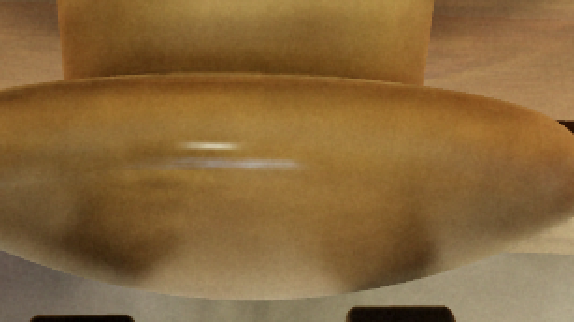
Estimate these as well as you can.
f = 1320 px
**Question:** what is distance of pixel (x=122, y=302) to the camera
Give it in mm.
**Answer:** 766

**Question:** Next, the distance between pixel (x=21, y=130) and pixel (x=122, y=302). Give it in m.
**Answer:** 0.705

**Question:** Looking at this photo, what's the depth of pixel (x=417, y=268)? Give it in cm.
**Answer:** 8.4

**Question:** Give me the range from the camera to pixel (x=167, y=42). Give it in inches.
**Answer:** 3.2

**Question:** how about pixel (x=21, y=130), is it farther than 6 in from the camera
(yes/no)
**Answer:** no

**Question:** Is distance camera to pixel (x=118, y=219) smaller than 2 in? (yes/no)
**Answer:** no

